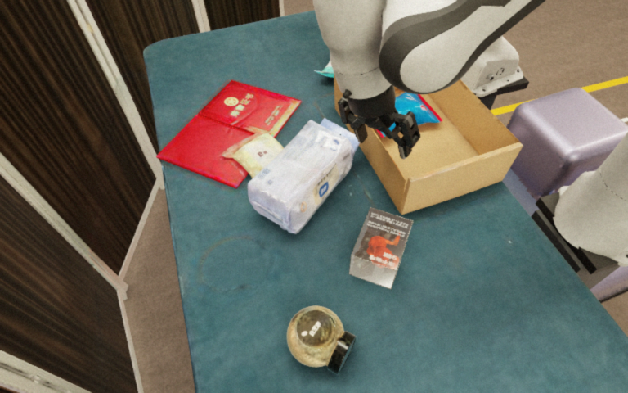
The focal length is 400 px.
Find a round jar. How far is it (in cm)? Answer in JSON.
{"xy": [319, 332], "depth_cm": 61.8}
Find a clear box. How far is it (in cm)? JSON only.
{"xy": [379, 236], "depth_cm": 71.6}
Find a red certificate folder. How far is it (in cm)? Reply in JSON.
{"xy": [240, 119], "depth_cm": 100.1}
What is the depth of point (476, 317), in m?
0.70
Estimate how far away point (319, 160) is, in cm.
78.9
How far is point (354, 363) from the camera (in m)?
0.66
